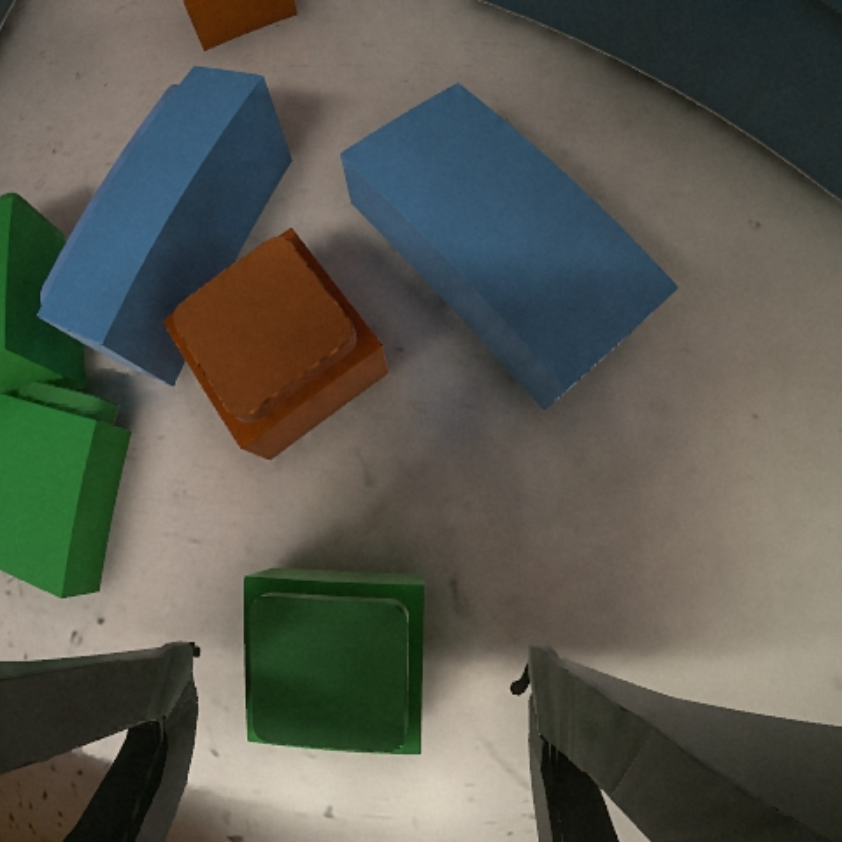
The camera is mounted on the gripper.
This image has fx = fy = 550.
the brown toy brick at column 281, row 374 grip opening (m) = 0.031
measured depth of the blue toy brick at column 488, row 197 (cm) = 9.8
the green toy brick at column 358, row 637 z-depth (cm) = 8.4
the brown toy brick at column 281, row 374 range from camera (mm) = 91
